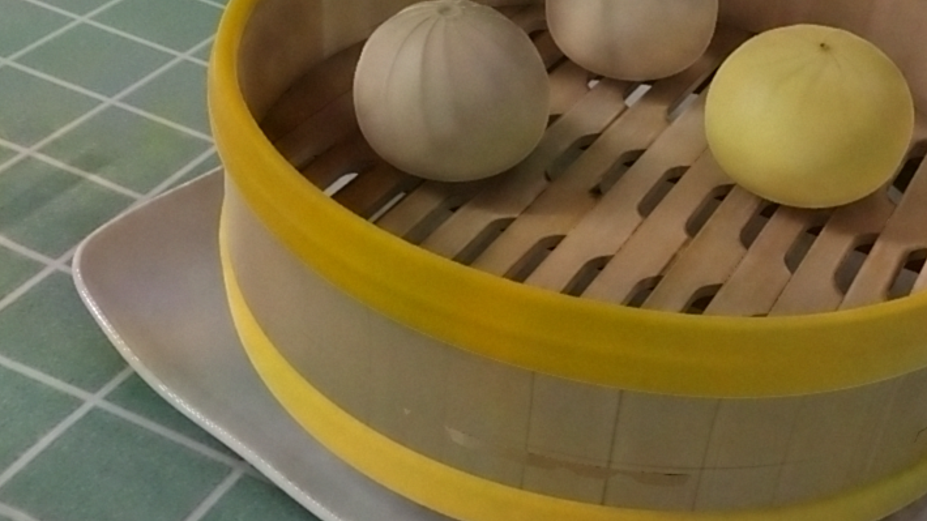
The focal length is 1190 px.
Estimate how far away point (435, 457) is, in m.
0.254
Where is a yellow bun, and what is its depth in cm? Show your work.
Position in the image: (776, 132)
Opposite edges: (705, 116), (913, 116)
Size in the image = 913 - 705 = 208 px
True size ≈ 5.4 cm
Distance = focal length * true size / size in the image = 1190 * 5.4 / 208 = 30.9 cm
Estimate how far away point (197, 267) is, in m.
0.340
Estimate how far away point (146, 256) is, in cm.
33.1
